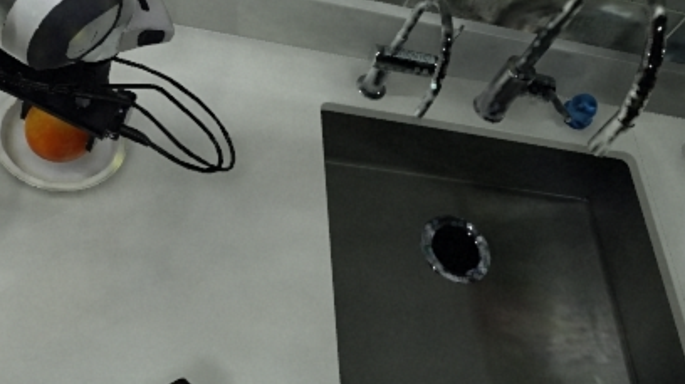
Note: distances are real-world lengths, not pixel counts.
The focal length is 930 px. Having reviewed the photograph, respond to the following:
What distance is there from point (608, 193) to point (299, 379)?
0.684 metres

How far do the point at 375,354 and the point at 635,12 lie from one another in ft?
1.993

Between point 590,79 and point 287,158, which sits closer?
point 287,158

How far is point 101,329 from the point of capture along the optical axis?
993mm

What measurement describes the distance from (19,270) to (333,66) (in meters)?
0.527

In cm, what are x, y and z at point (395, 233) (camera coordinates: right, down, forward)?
(7.7, 6.1, 136.8)

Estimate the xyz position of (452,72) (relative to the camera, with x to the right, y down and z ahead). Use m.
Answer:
(0.163, -0.177, 1.381)

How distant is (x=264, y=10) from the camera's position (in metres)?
1.238

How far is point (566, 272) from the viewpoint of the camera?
144.6cm

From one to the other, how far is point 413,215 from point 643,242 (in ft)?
1.135

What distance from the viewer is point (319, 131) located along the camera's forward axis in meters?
1.241

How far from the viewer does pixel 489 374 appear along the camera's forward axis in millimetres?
1298

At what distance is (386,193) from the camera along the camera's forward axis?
1402 millimetres

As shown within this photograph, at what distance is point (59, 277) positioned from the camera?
1006mm

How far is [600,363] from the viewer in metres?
1.377

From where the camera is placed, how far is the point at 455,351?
4.261 ft

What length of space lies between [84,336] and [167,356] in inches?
3.47

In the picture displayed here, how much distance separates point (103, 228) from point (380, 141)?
0.467 meters

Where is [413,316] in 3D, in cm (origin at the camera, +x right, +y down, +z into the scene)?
(9.9, 17.2, 130.5)
